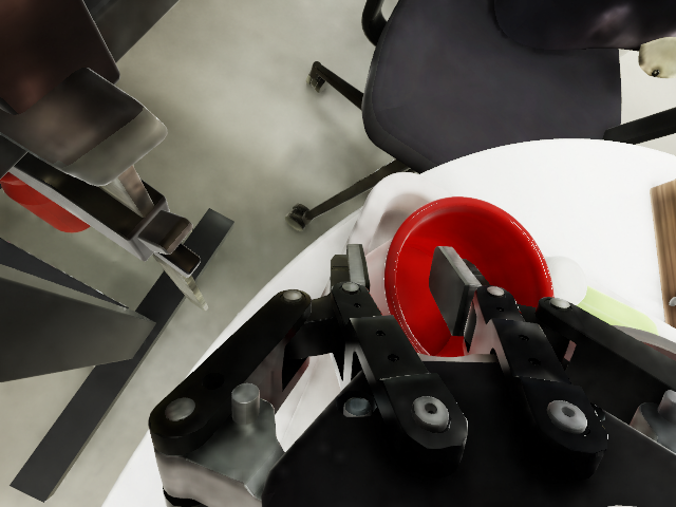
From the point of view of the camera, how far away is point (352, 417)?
78 mm

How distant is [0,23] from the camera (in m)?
0.04

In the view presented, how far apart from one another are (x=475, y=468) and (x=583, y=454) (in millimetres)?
18

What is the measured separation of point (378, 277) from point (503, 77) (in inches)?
27.02

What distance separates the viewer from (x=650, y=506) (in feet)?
0.21

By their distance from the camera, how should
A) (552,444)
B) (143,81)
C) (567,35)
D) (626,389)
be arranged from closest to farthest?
(552,444)
(626,389)
(567,35)
(143,81)

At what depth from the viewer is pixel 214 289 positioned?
0.93 m

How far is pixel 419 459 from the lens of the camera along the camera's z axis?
66mm

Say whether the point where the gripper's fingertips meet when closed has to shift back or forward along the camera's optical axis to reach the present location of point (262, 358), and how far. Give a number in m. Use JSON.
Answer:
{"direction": "back", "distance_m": 0.076}

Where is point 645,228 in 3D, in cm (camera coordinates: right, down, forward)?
(27.5, -2.2, 34.2)

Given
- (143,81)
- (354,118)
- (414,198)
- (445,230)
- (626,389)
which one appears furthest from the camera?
(354,118)

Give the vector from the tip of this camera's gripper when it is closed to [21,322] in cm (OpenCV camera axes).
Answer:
(-25.8, 4.6, 11.2)

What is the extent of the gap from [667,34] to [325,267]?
2.723 ft

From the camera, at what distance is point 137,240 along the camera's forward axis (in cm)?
12.6

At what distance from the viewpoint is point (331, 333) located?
119mm

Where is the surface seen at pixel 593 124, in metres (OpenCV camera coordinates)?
(0.497, -0.252, 0.747)

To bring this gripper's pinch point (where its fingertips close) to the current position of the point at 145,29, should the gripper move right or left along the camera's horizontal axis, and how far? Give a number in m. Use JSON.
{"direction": "left", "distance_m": 0.081}

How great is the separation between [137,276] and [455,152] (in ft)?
2.41

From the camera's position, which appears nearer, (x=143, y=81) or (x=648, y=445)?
(x=648, y=445)

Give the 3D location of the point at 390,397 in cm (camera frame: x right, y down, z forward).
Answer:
(1.0, 2.7, 7.2)

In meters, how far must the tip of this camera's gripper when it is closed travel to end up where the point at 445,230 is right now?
0.07

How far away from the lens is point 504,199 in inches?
11.95

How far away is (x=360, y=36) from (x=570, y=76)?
0.69m

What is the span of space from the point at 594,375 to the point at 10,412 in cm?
101.9

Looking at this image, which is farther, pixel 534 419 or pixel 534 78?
pixel 534 78

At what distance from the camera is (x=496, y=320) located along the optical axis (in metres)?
0.10

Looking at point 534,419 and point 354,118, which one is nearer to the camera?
point 534,419
